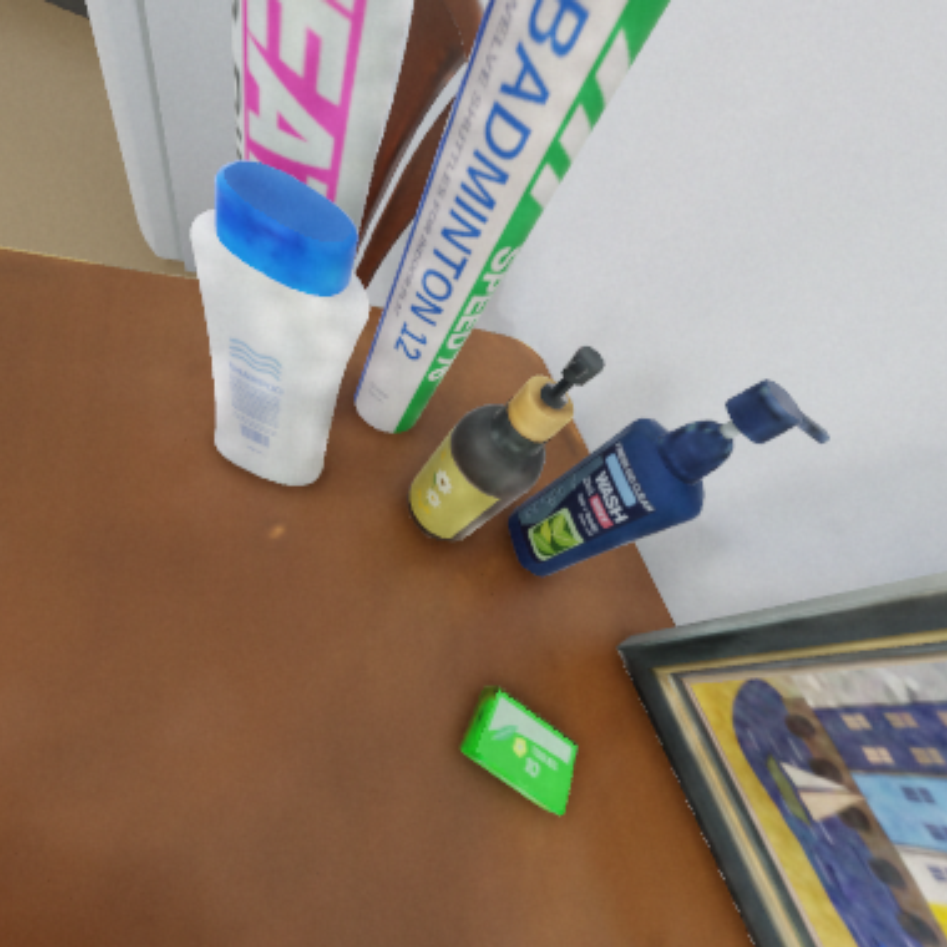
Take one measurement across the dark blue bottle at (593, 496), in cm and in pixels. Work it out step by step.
True size ≈ 7.0 cm
Edge pixels: (573, 467), (625, 542)
Apparent size = √((625 − 573)² + (542 − 467)²) = 91 px
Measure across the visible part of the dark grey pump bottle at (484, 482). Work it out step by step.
True size ≈ 6.7 cm
Edge pixels: (443, 441), (507, 505)
Apparent size = √((507 − 443)² + (505 − 441)²) = 91 px
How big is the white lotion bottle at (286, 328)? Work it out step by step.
True size ≈ 20.0 cm
Edge pixels: (266, 164), (305, 483)
Apparent size = √((305 − 266)² + (483 − 164)²) = 321 px
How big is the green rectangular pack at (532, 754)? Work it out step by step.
True size ≈ 8.7 cm
Edge pixels: (473, 714), (570, 781)
Apparent size = √((570 − 473)² + (781 − 714)²) = 118 px
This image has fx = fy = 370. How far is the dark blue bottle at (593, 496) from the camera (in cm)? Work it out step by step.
Distance from the camera = focal length × true size ÷ apparent size = 370 × 7.0 ÷ 91 = 28.5 cm
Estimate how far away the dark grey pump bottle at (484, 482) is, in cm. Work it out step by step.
Distance from the camera = focal length × true size ÷ apparent size = 370 × 6.7 ÷ 91 = 27.2 cm
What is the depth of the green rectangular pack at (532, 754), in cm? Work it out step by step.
Distance from the camera = focal length × true size ÷ apparent size = 370 × 8.7 ÷ 118 = 27.3 cm
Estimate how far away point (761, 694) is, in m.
0.299
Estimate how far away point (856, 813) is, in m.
0.261
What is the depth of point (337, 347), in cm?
19.2
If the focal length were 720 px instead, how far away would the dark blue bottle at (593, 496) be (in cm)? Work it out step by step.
Distance from the camera = focal length × true size ÷ apparent size = 720 × 7.0 ÷ 91 = 55.4 cm
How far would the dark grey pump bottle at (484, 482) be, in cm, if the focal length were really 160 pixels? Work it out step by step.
Distance from the camera = focal length × true size ÷ apparent size = 160 × 6.7 ÷ 91 = 11.8 cm
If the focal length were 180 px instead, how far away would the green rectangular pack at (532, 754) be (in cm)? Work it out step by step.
Distance from the camera = focal length × true size ÷ apparent size = 180 × 8.7 ÷ 118 = 13.3 cm
